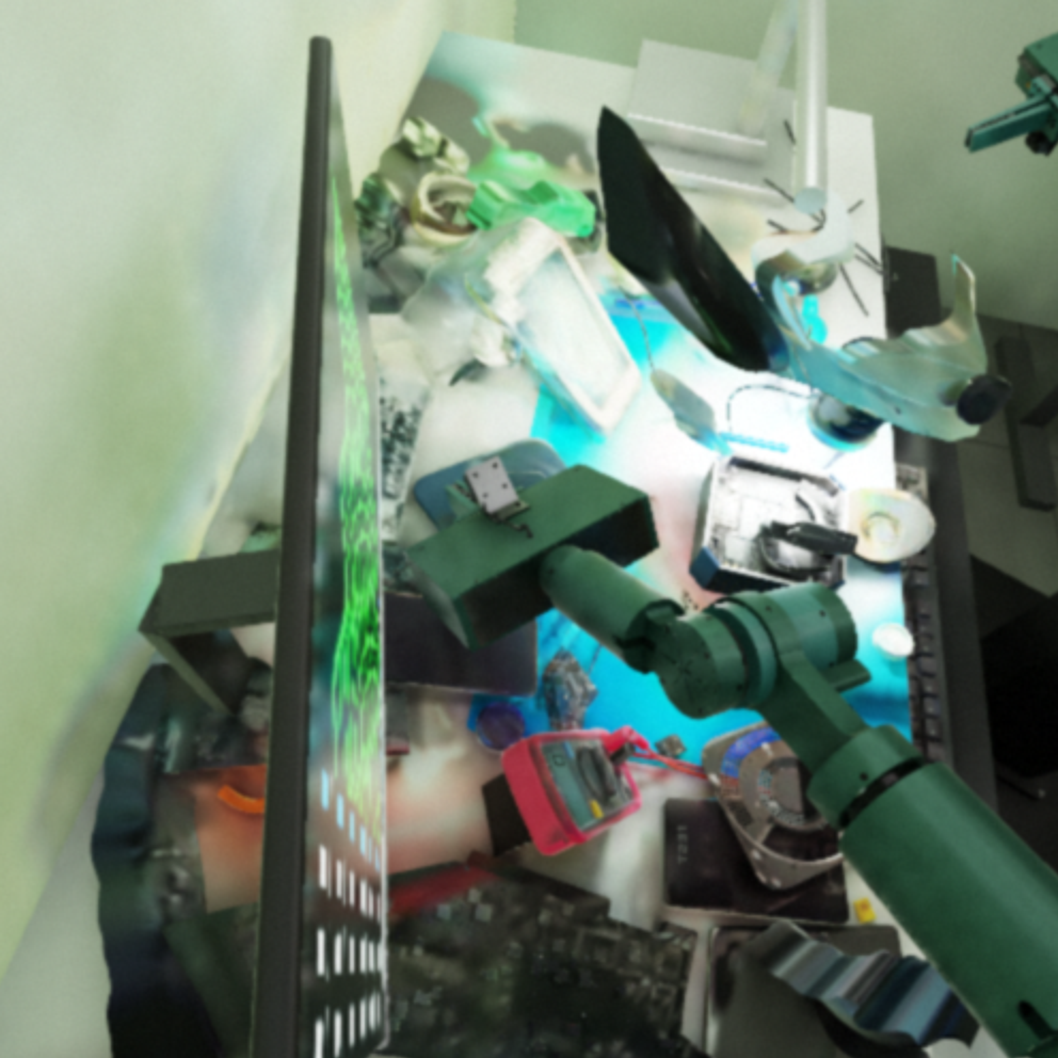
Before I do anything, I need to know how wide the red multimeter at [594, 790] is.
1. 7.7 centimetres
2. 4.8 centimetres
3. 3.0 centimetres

1. 7.7 centimetres

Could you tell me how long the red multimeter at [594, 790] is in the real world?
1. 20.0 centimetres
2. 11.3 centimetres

2. 11.3 centimetres

